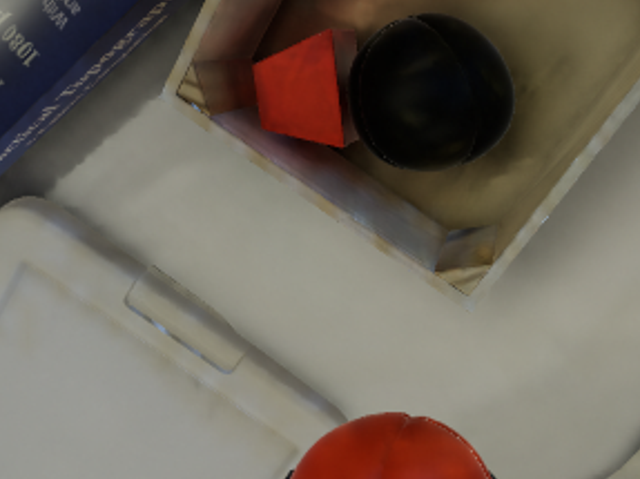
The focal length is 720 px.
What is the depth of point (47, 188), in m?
0.339
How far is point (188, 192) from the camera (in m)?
0.325
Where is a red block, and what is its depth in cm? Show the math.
Position in the image: (297, 81)
Edges: (304, 40), (306, 140)
Span in the image = sqrt((306 - 304)^2 + (140 - 40)^2) = 100 px
Physical span: about 3.4 cm
Depth = focal length * physical span / span in the image = 720 * 3.4 / 100 = 24.5 cm
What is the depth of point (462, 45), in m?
0.239
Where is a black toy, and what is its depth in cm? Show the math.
Position in the image: (404, 94)
Edges: (347, 91), (515, 91)
Span in the image = 515 - 347 = 168 px
Physical span: about 5.8 cm
Depth = focal length * physical span / span in the image = 720 * 5.8 / 168 = 24.9 cm
